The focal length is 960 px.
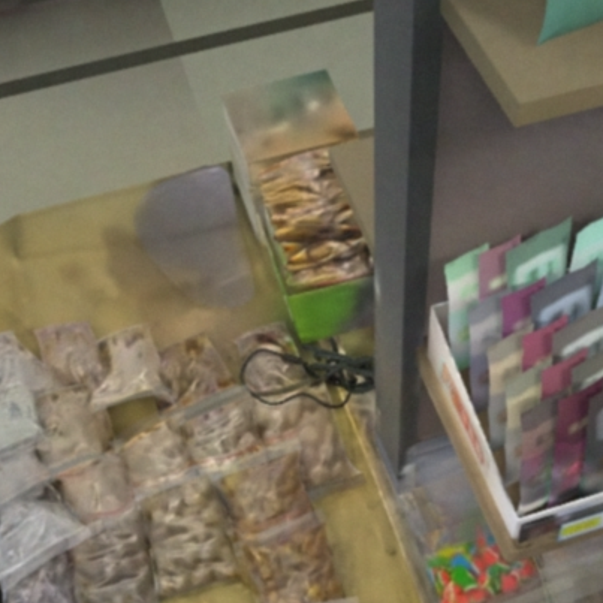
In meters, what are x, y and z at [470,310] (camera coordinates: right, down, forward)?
(0.166, 0.009, 0.944)

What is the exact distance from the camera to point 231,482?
1.39 metres

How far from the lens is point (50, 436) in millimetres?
1463

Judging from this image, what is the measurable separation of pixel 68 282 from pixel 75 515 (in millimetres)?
509

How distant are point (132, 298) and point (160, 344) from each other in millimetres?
121

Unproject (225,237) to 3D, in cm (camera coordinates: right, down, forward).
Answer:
(-14.2, -12.0, 180.5)

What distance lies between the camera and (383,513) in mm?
1409

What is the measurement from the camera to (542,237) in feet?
3.27

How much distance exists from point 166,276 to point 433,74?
100.0 cm

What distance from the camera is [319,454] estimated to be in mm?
1432

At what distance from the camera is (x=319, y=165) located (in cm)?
158.8

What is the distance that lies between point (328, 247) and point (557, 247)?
1.801ft

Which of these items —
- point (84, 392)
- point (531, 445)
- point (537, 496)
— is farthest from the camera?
point (84, 392)

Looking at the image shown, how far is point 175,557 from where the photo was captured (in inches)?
53.32

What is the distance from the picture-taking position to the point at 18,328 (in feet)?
5.58

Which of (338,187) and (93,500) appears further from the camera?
(338,187)

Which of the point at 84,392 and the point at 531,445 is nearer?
the point at 531,445

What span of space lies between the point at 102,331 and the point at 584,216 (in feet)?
3.01

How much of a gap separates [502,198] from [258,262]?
0.81 metres

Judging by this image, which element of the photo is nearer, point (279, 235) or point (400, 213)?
point (400, 213)

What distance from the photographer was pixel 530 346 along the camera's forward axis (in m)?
0.93

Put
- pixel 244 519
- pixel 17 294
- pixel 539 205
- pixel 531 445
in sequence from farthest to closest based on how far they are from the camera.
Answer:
pixel 17 294
pixel 244 519
pixel 539 205
pixel 531 445

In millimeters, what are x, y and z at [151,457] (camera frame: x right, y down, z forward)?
(-223, 233, 1441)
